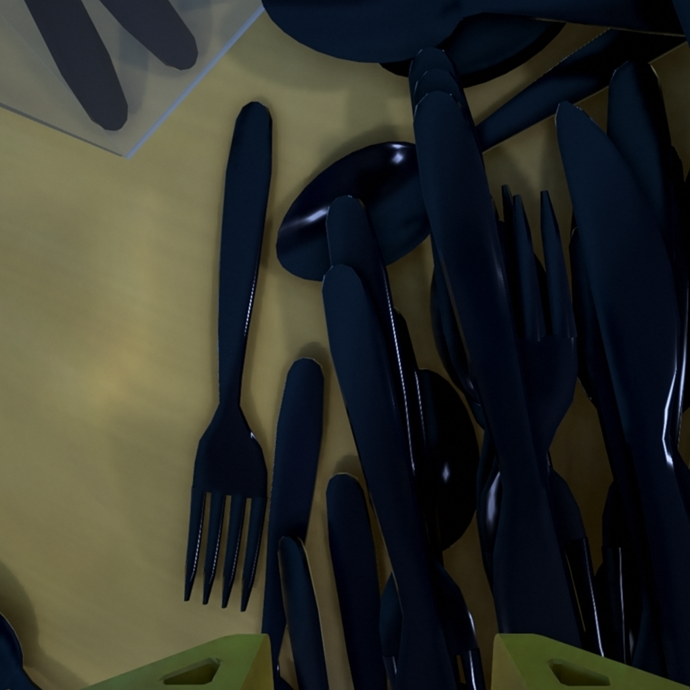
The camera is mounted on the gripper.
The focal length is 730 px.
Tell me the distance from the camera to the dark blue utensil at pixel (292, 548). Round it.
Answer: The depth is 20 cm.
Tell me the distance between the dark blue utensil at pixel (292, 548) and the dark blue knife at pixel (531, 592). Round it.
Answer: I get 7 cm.
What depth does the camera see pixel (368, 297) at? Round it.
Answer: Looks like 17 cm.
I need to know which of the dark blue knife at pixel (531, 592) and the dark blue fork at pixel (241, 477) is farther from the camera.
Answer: The dark blue fork is farther.
